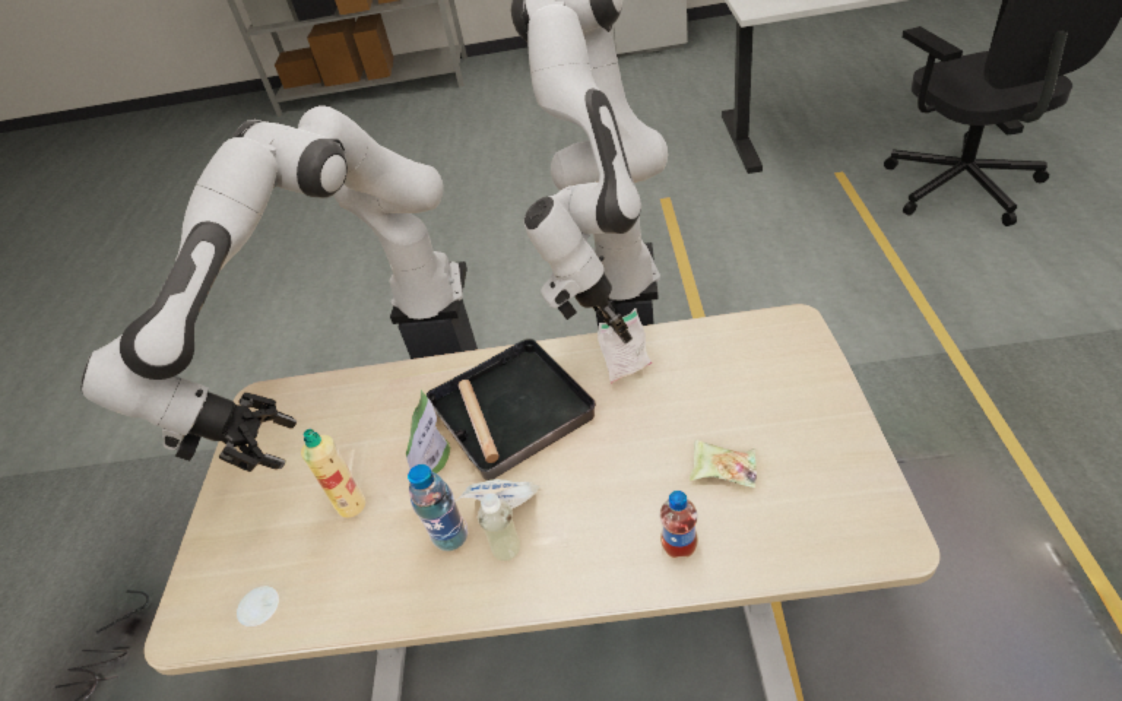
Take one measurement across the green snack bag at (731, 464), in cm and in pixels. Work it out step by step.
Real size ≈ 11.6 cm
Opposite edges: (694, 460), (756, 467)
Apparent size = √((756 - 694)² + (467 - 460)²) = 62 px
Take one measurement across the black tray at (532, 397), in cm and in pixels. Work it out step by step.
Real size ≈ 28.1 cm
Opposite edges: (454, 439), (566, 371)
Apparent size = √((566 - 454)² + (439 - 371)²) = 131 px
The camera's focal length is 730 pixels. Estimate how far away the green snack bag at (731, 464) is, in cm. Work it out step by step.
Distance from the camera = focal length × real size / apparent size = 730 × 11.6 / 62 = 136.6 cm
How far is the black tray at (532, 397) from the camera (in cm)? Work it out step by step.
Distance from the camera = focal length × real size / apparent size = 730 × 28.1 / 131 = 156.6 cm
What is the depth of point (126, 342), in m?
1.083
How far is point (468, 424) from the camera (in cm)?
155.0
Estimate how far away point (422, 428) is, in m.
1.385
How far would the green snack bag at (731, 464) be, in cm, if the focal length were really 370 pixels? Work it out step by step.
Distance from the camera = focal length × real size / apparent size = 370 × 11.6 / 62 = 69.2 cm
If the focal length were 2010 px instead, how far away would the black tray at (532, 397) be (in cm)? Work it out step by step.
Distance from the camera = focal length × real size / apparent size = 2010 × 28.1 / 131 = 431.2 cm
